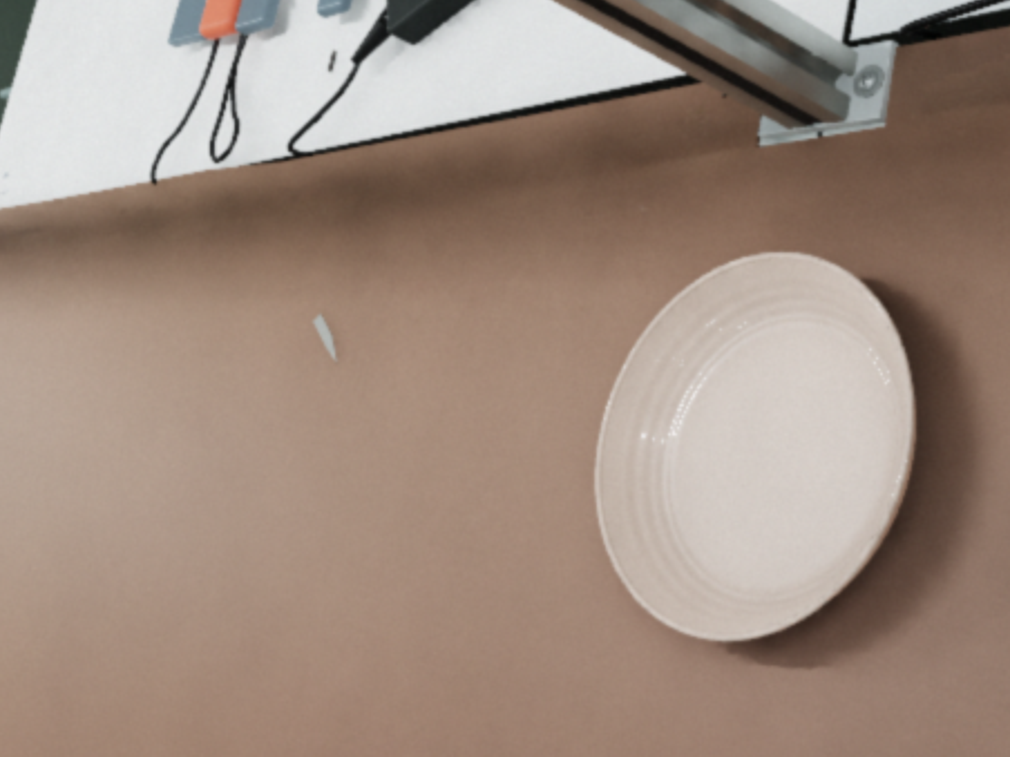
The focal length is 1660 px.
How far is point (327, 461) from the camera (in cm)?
115.6
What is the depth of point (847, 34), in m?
0.912
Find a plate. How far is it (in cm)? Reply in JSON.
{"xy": [729, 449], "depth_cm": 85.9}
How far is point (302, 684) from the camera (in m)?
1.099
